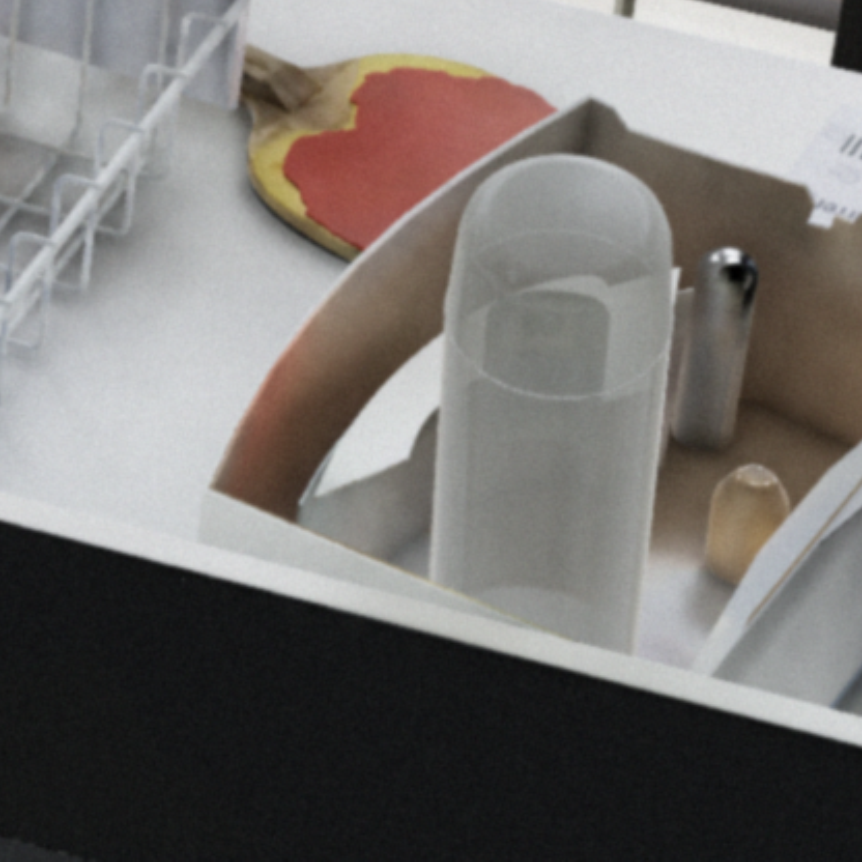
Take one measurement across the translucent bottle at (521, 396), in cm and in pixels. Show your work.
True size ≈ 8.3 cm
Opposite edges: (441, 388), (662, 412)
Size in pixels = √((662 − 441)² + (412 − 388)²) = 222 px
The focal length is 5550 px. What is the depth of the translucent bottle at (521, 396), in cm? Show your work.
Depth = focal length × true size ÷ size in pixels = 5550 × 8.3 ÷ 222 = 207.5 cm
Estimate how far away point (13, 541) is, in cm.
201.4
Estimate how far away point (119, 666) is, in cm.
203.3
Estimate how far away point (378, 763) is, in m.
2.02
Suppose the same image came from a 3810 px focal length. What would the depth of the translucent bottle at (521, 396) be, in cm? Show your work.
Depth = focal length × true size ÷ size in pixels = 3810 × 8.3 ÷ 222 = 142.4 cm
